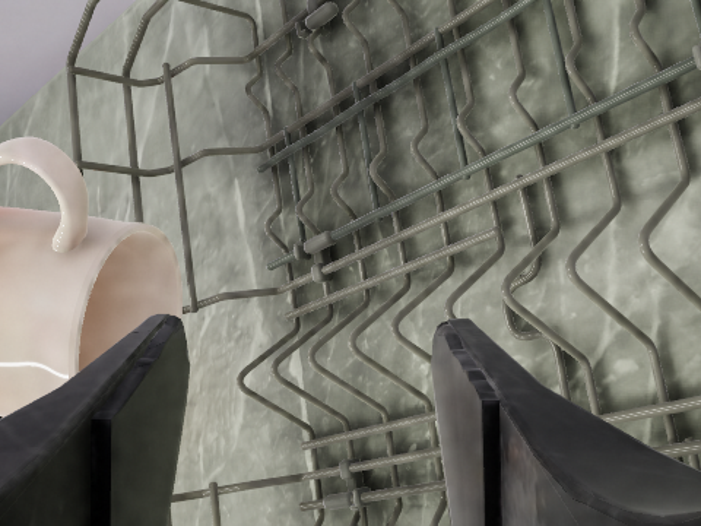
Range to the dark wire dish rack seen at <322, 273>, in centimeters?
45.8 centimeters
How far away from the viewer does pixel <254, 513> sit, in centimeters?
51.2 centimeters
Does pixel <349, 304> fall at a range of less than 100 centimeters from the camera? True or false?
true
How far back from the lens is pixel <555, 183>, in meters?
0.363 meters
